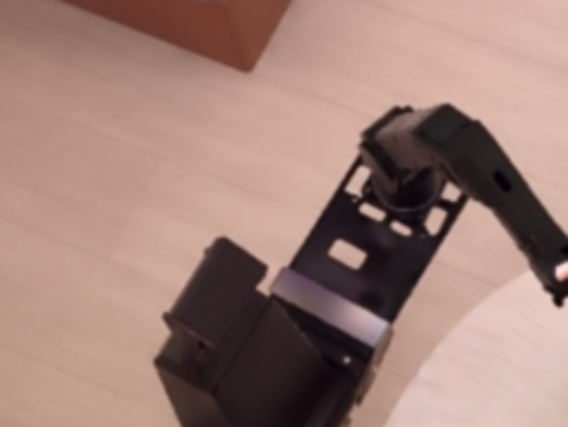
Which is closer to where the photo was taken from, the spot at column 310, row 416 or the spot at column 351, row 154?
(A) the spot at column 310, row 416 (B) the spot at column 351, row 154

(A) the spot at column 310, row 416

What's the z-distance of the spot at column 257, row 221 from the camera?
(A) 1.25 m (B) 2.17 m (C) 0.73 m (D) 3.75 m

(D) 3.75 m

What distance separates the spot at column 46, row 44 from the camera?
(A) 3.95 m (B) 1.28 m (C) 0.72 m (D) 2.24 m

(A) 3.95 m

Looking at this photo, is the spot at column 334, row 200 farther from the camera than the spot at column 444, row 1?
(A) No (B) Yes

(A) No

